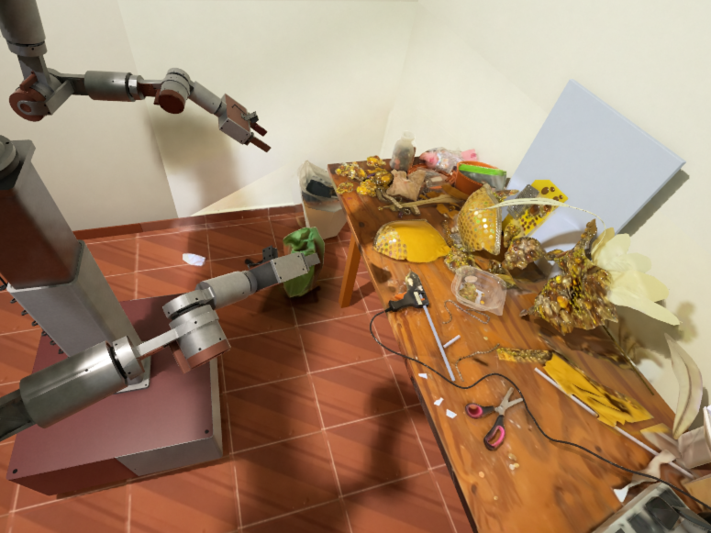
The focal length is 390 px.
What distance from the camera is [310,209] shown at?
2.007m

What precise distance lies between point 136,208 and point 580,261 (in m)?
1.987

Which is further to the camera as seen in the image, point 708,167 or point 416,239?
point 416,239

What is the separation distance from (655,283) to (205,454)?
4.466 ft

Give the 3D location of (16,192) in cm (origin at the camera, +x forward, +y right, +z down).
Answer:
(63.5, -59.4, -13.0)

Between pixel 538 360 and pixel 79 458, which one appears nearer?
pixel 538 360

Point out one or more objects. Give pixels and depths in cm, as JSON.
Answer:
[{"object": "curved yellow shell", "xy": [420, 234], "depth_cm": 112.7}, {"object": "beaded craft ornament", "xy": [575, 302], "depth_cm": 88.6}]

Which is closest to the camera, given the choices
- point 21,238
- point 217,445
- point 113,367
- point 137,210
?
point 113,367

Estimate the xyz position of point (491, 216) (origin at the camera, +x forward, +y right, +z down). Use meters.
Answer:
(1.094, 0.363, -0.138)

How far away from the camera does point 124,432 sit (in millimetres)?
1175

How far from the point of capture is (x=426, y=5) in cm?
160.5

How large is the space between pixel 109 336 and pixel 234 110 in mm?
733

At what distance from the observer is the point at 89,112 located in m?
1.535

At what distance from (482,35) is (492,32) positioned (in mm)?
52

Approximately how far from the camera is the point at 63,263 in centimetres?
80.9

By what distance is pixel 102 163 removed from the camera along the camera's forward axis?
172.0 cm

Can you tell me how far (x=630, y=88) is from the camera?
3.040ft

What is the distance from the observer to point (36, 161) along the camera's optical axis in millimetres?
1609
